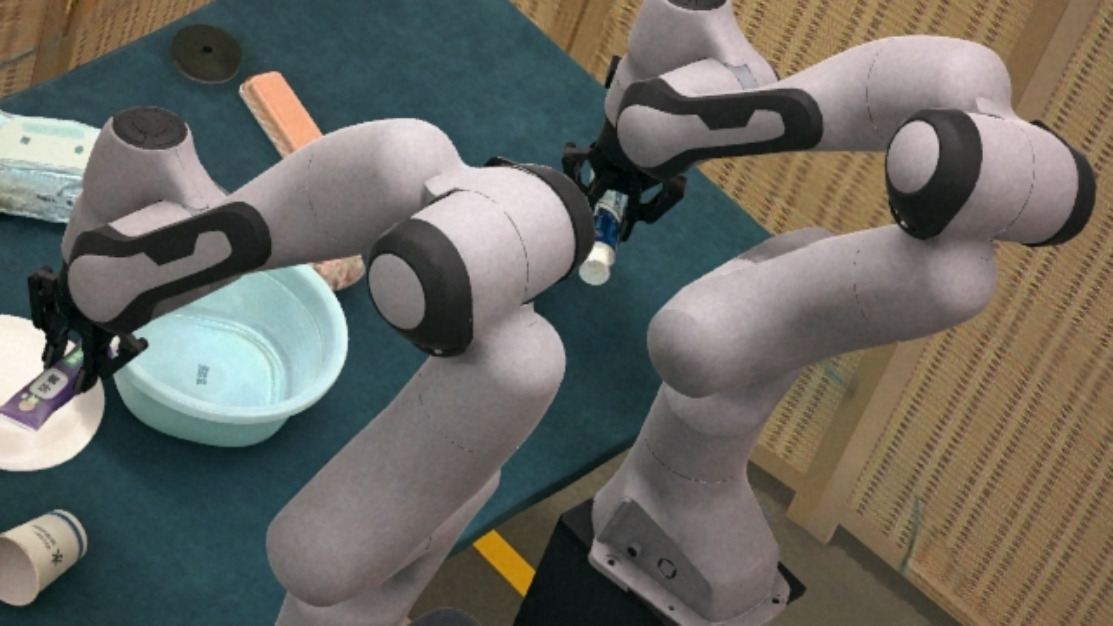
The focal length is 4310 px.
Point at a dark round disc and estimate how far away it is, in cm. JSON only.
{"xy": [206, 56], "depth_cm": 470.1}
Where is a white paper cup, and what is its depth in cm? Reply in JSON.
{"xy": [37, 541], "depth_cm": 409.6}
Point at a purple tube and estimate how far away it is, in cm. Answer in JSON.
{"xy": [28, 399], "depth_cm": 413.0}
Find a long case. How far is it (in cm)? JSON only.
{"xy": [280, 115], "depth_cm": 465.7}
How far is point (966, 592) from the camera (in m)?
5.44
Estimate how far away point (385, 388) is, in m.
4.46
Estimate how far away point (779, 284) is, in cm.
408.0
